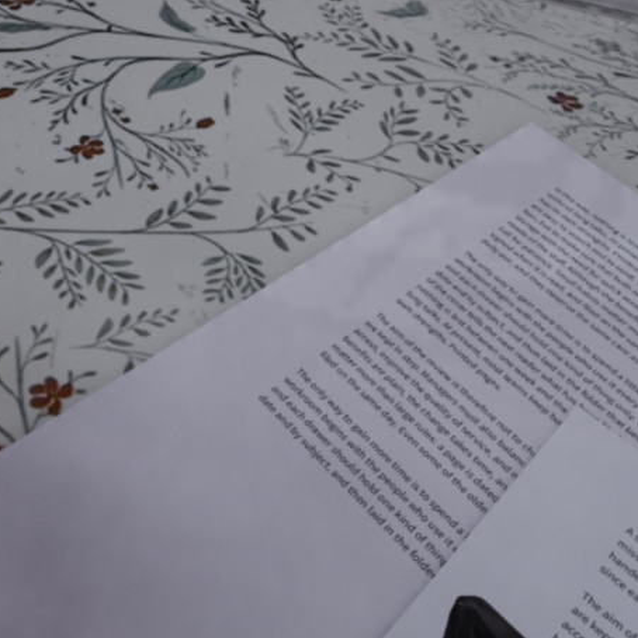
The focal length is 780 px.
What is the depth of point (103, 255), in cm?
27.7
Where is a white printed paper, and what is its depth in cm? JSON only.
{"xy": [318, 482], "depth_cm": 23.0}
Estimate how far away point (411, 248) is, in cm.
29.2
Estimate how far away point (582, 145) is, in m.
0.34
